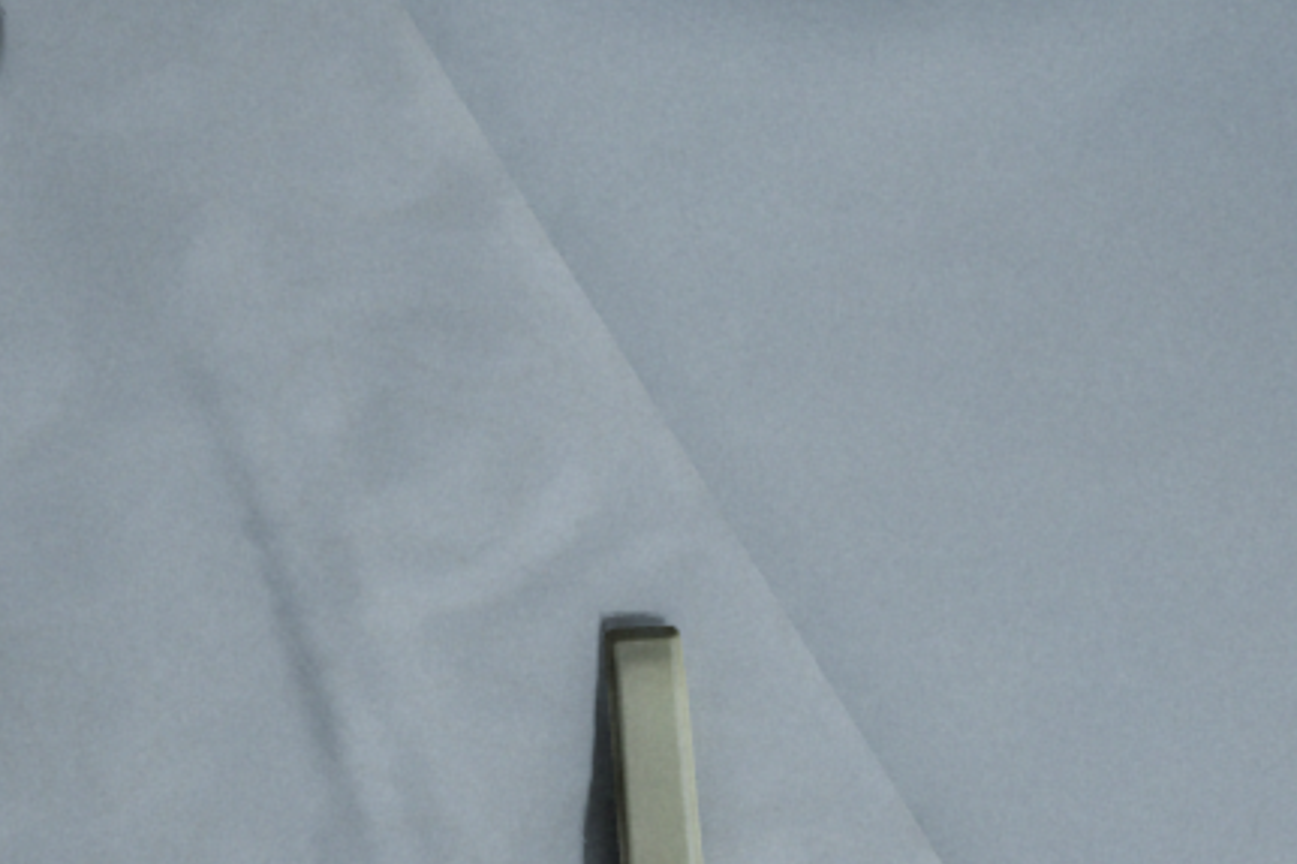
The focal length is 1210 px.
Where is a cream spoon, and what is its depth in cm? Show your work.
Position in the image: (654, 754)
Edge pixels: (614, 766), (694, 759)
Size in the image = √((694 - 614)² + (766 - 759)²) = 80 px
Physical size ≈ 1.2 cm
Distance from the camera = focal length × physical size / size in the image = 1210 × 1.2 / 80 = 18.1 cm
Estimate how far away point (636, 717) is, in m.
0.174
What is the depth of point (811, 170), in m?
0.156
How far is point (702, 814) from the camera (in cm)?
18.2
